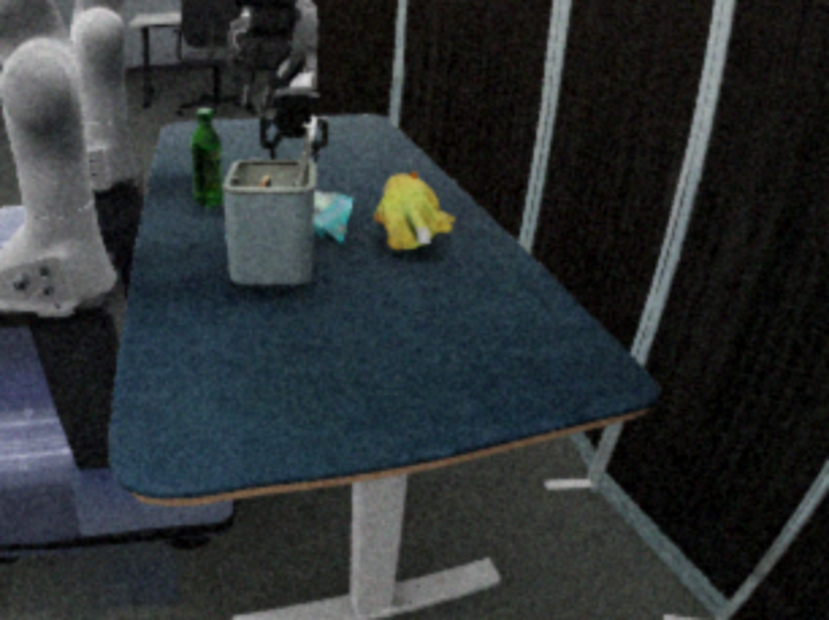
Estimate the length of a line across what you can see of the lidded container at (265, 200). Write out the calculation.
Physical size ≈ 13.3 cm
Opposite edges: (224, 200), (314, 200)
Size in pixels = 314 - 224 = 90 px
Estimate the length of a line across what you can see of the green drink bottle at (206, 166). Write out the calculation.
Physical size ≈ 17.0 cm
Opposite edges: (204, 124), (209, 208)
Size in pixels = √((209 - 204)² + (208 - 124)²) = 84 px
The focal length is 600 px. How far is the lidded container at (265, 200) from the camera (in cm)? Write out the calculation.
Distance = focal length · physical size / size in pixels = 600 · 13.3 / 90 = 88.7 cm
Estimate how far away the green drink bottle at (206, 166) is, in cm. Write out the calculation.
Distance = focal length · physical size / size in pixels = 600 · 17.0 / 84 = 121.4 cm
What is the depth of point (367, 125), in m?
1.793
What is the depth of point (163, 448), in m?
0.618
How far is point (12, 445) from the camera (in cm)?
98.2
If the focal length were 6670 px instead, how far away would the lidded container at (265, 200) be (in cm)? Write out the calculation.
Distance = focal length · physical size / size in pixels = 6670 · 13.3 / 90 = 985.7 cm
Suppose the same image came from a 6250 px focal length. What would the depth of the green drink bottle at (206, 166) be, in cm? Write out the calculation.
Distance = focal length · physical size / size in pixels = 6250 · 17.0 / 84 = 1264.9 cm
